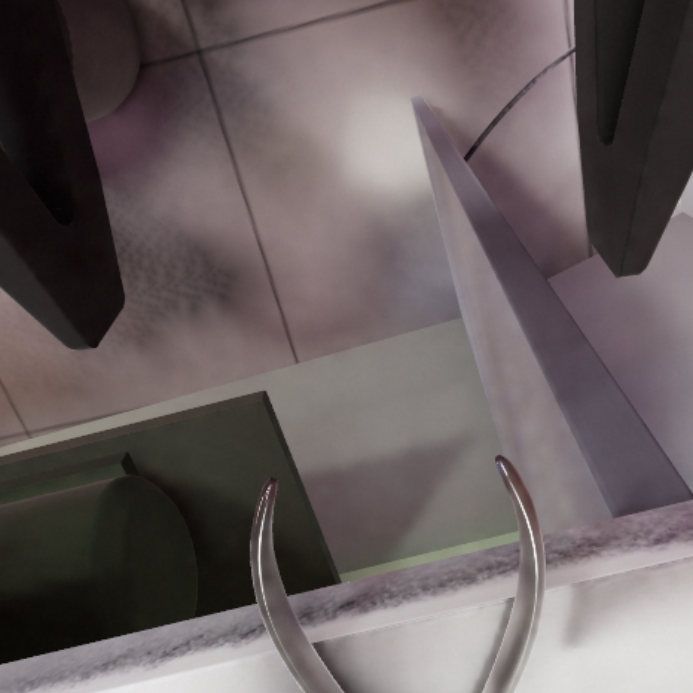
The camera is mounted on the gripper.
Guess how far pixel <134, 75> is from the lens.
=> Roughly 95 cm
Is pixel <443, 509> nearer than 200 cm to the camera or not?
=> Yes
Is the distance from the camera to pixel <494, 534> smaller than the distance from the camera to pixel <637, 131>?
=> No
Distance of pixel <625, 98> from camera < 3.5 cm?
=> No
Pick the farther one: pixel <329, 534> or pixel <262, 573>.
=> Pixel <329, 534>
